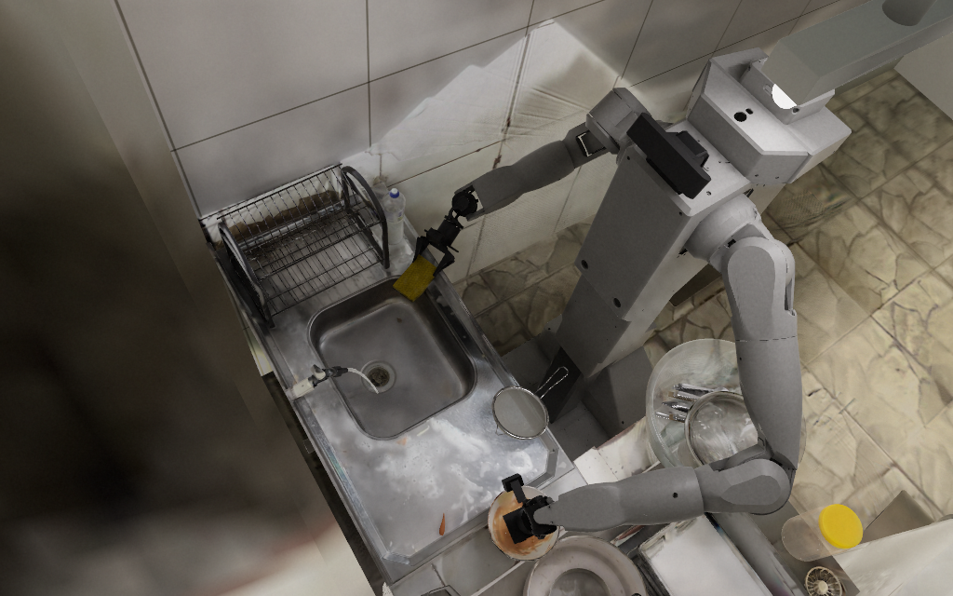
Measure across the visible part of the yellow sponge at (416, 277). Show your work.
True size ≈ 12.6 cm
Edge pixels: (402, 295), (430, 262)
Apparent size = √((430 - 402)² + (295 - 262)²) = 43 px
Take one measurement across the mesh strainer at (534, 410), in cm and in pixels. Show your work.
True size ≈ 12.5 cm
Edge pixels: (527, 389), (543, 433)
Apparent size = √((543 - 527)² + (433 - 389)²) = 47 px
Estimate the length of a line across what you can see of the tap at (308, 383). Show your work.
True size ≈ 13.9 cm
Edge pixels: (286, 396), (341, 366)
Apparent size = √((341 - 286)² + (396 - 366)²) = 63 px
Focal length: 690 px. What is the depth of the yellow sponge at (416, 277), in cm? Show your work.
Depth = focal length · true size / apparent size = 690 · 12.6 / 43 = 202.2 cm
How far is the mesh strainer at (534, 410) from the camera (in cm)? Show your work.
Depth = focal length · true size / apparent size = 690 · 12.5 / 47 = 183.5 cm
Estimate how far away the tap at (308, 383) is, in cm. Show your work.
Depth = focal length · true size / apparent size = 690 · 13.9 / 63 = 152.2 cm
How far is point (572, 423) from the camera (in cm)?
248.4
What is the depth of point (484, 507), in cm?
167.3
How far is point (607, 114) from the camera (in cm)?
145.1
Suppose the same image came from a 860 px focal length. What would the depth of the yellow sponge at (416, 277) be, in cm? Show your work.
Depth = focal length · true size / apparent size = 860 · 12.6 / 43 = 252.0 cm
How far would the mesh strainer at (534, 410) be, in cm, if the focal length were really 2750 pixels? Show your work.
Depth = focal length · true size / apparent size = 2750 · 12.5 / 47 = 731.4 cm
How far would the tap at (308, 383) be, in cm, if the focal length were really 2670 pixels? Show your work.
Depth = focal length · true size / apparent size = 2670 · 13.9 / 63 = 589.1 cm
